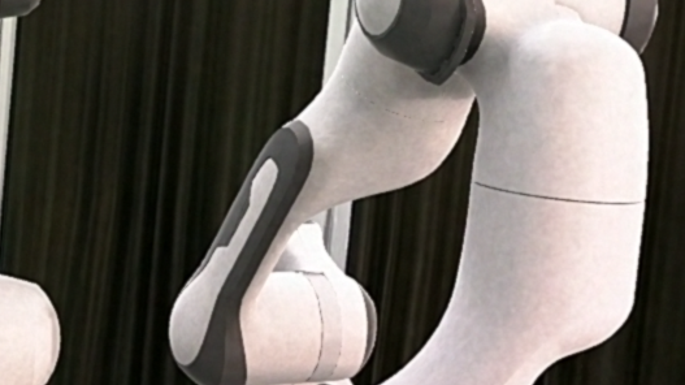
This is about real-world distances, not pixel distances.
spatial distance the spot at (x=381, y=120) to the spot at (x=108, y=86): 1.1 m
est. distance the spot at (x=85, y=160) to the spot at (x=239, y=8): 0.3 m
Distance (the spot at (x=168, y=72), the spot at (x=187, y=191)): 0.2 m
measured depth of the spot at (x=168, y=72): 2.0 m
